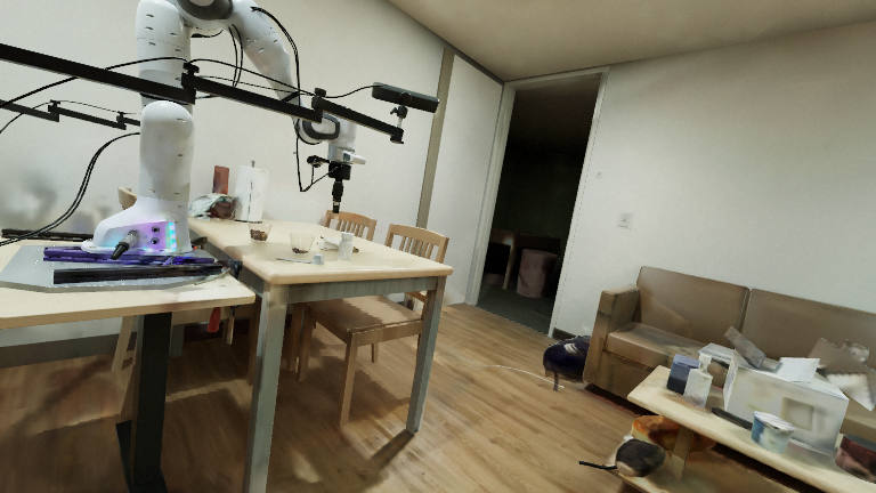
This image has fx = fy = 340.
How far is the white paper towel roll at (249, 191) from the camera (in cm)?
173.1
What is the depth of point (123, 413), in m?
1.34
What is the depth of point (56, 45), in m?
1.45
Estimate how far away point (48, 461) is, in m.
1.11
